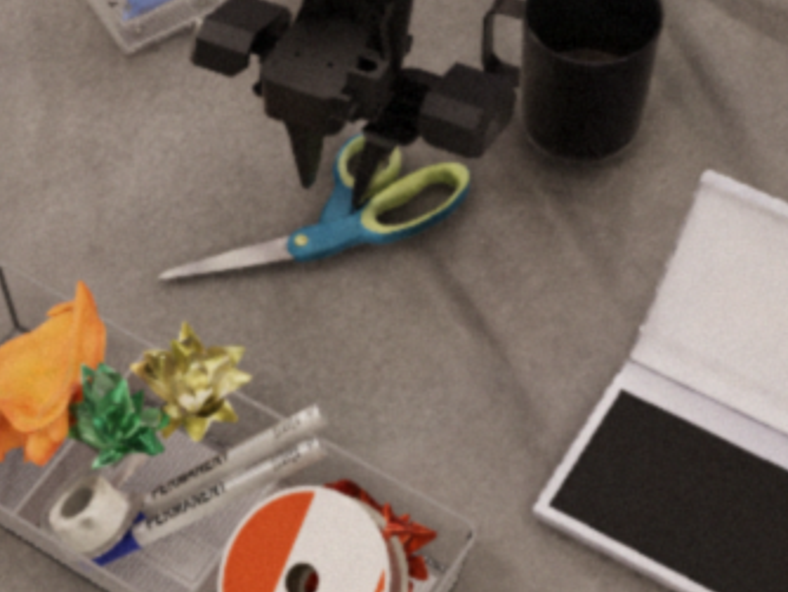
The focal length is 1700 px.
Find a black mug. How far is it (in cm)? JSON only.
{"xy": [602, 107], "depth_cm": 102.7}
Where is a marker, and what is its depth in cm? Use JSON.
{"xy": [171, 494], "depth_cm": 93.8}
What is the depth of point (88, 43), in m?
1.175
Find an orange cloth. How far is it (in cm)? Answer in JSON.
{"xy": [34, 376], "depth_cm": 94.3}
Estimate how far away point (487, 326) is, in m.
1.024
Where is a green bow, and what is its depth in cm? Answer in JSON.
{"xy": [119, 430], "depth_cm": 90.8}
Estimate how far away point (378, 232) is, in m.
1.051
